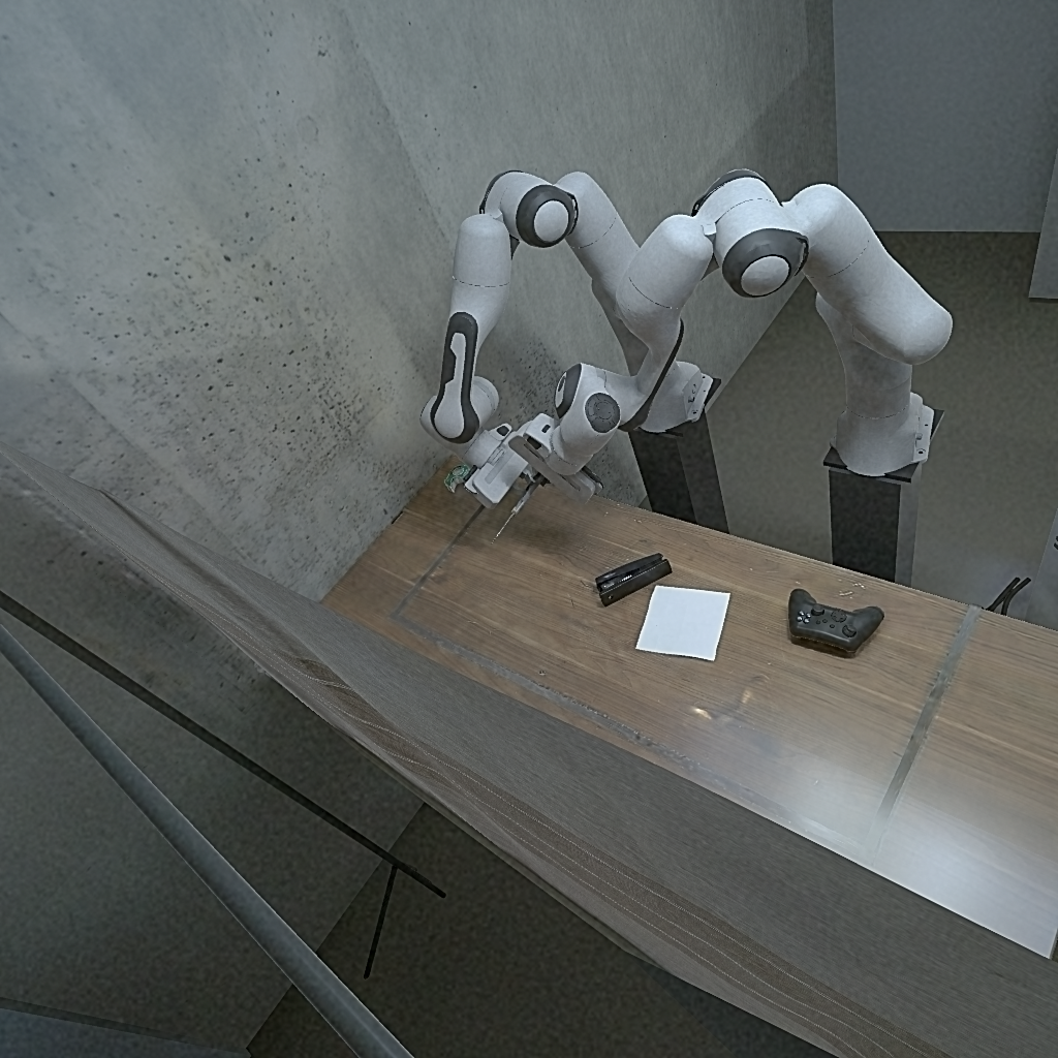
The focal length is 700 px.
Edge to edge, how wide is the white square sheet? I'd put it at 0.15 m.
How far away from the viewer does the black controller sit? 1.22 m or so.
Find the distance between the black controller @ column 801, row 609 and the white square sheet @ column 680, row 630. About 0.22 m, straight-line.
